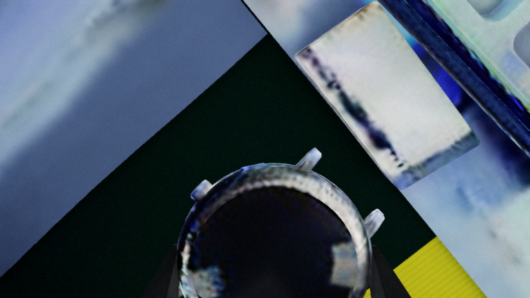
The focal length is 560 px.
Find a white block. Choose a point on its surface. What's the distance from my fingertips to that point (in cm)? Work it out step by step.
Where the fingertips would meet: at (274, 243), depth ≈ 13.5 cm
White block: at (390, 103), depth ≈ 18.2 cm
Forward = object depth − fingertip depth = 18.2 − 13.5 = 4.7 cm
Right of the fingertips ≈ 3.9 cm
Down from the fingertips ≈ -3.8 cm
Total distance = √(forward² + right² + down²) = √(4.7² + 3.9² + (-3.8)²) = 7.2 cm
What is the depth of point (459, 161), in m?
0.209
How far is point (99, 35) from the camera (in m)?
0.202
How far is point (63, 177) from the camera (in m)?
0.211
